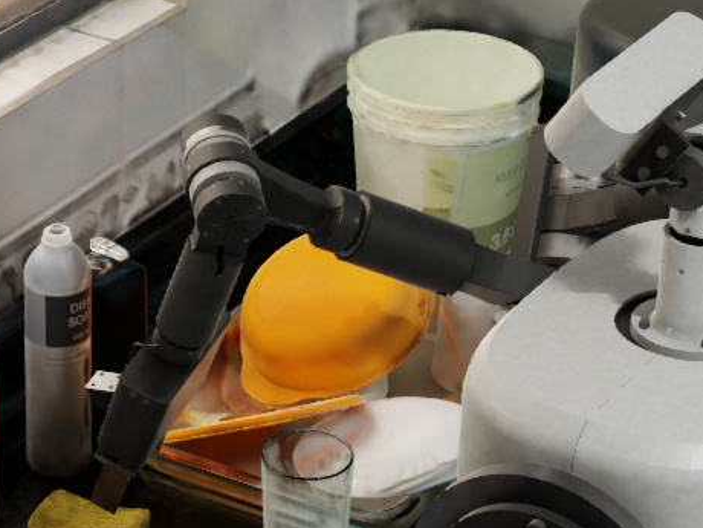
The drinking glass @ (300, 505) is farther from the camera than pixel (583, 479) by 0.72 metres.
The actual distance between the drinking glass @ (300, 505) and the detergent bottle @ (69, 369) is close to 0.28 metres.
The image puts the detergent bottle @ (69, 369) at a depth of 2.57 metres.
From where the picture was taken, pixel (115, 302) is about 2.64 metres away.
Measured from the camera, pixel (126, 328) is 2.66 metres away.
